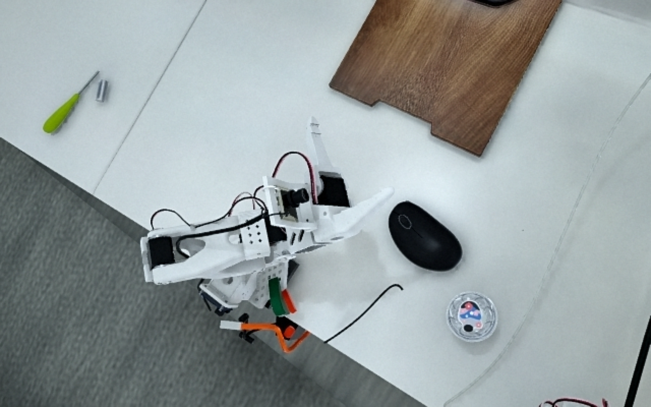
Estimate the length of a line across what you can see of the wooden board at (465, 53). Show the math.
True size ≈ 25.1 cm
Edge pixels: (372, 7), (520, 81)
Size in pixels = √((520 - 372)² + (81 - 7)²) = 165 px
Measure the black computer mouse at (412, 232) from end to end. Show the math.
True size ≈ 11.4 cm
Edge pixels: (389, 213), (455, 266)
Size in pixels = √((455 - 389)² + (266 - 213)²) = 85 px
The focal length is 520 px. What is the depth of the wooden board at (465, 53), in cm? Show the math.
Distance = focal length × true size / size in pixels = 520 × 25.1 / 165 = 79.1 cm
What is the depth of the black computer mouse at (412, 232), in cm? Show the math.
Distance = focal length × true size / size in pixels = 520 × 11.4 / 85 = 69.7 cm
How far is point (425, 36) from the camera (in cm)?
77.7
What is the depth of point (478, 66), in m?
0.75
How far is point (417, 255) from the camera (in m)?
0.70
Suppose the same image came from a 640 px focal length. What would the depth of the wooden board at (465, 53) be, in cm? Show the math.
Distance = focal length × true size / size in pixels = 640 × 25.1 / 165 = 97.4 cm
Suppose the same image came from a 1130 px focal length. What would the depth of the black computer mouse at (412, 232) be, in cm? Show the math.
Distance = focal length × true size / size in pixels = 1130 × 11.4 / 85 = 151.6 cm
